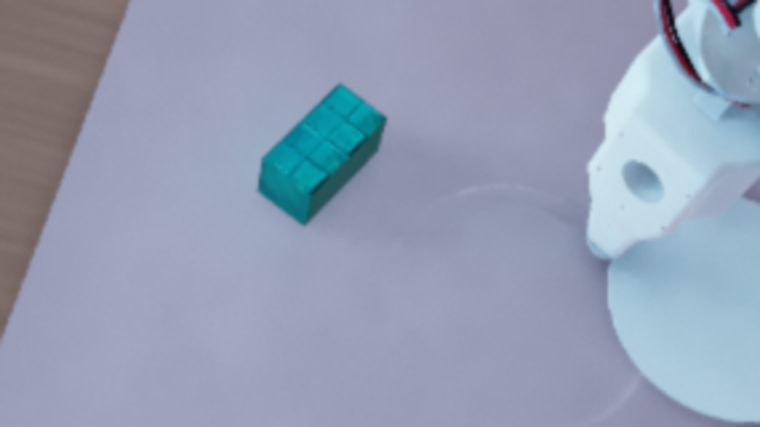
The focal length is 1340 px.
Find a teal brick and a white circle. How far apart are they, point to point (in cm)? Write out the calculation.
Teal brick: pixel (308, 188), depth ~ 42.0 cm
White circle: pixel (734, 348), depth ~ 46.1 cm
Gap in the image plane ~ 14.8 cm
Depth gap = 46.1 - 42.0 = 4.1 cm
Distance = sqrt(gap in the image plane**2 + depth gap**2) = sqrt(14.8**2 + 4.1**2) = 15.4 cm
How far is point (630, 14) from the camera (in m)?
0.513
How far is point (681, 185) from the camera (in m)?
0.370
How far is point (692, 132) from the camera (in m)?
0.368
